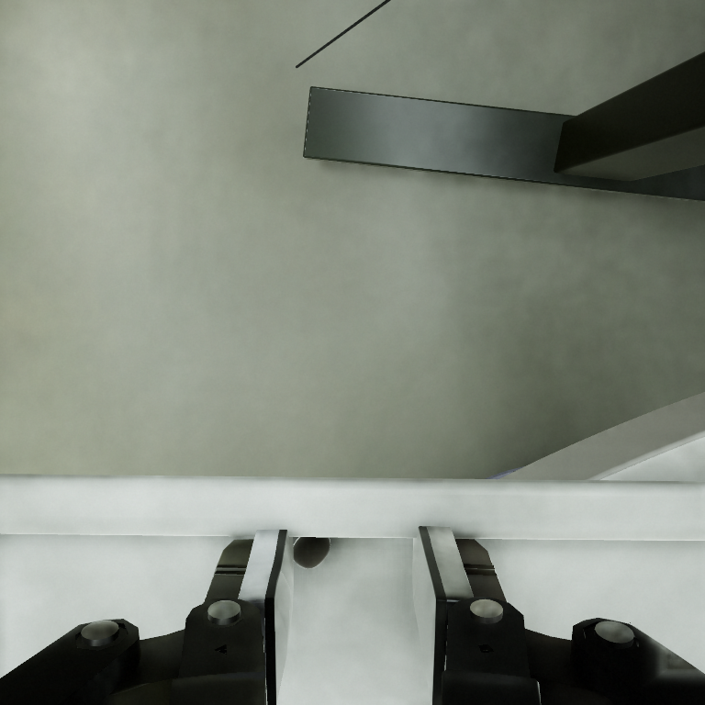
### closer to camera: the point at (196, 561) or the point at (506, 530)?
The point at (506, 530) is closer to the camera.

### For this image, determine the depth of the point at (2, 536). [inches]
Roughly 7.3 in from the viewpoint.

### Find the distance between the point at (244, 415) and the camera. [inches]
Looks like 36.5 in.

### Give me the depth of the point at (42, 89). [inches]
The depth is 34.2 in.

### What's the length of the vector from the point at (196, 561) to the point at (333, 99)? [inches]
I'd say 27.5 in.

